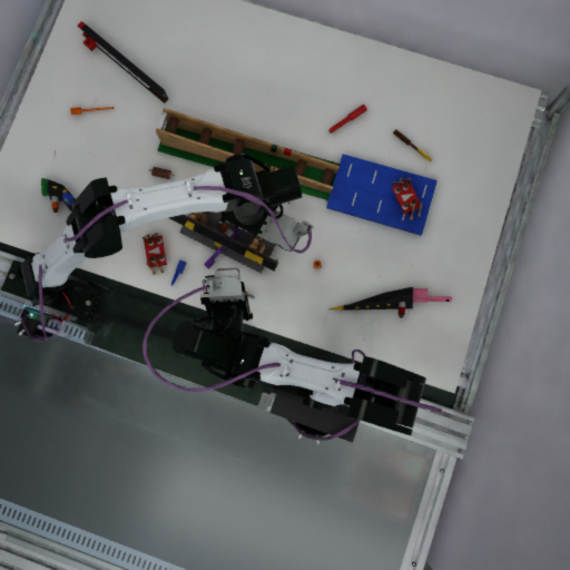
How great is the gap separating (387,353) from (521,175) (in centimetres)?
49.7

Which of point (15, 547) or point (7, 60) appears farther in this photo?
point (7, 60)

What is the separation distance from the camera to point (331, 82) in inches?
57.50

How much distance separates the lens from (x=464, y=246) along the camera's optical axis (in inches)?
54.79

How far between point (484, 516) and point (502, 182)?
711 mm

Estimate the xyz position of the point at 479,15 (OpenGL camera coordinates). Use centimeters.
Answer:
(38.6, 53.7, -128.6)

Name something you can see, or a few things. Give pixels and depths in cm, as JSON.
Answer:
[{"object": "stern", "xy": [66, 196], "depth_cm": 137.1}, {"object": "long black beam", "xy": [90, 35], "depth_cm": 145.2}, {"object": "crew", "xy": [156, 256], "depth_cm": 138.0}, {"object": "prow", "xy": [401, 298], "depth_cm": 133.7}]

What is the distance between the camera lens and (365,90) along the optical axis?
1455 millimetres

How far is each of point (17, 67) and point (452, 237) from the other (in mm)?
1081

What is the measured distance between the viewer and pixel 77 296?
1.37 m

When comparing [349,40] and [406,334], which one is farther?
[349,40]

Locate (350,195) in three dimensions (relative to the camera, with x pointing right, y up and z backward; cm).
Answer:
(14.1, 19.4, -139.7)

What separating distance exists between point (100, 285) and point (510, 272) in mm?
892

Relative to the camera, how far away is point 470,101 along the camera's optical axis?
1.45 m

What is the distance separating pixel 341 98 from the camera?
1.45m

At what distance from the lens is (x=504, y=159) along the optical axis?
142.1 centimetres

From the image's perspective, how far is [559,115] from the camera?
57.93 inches

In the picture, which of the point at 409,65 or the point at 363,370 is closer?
the point at 363,370
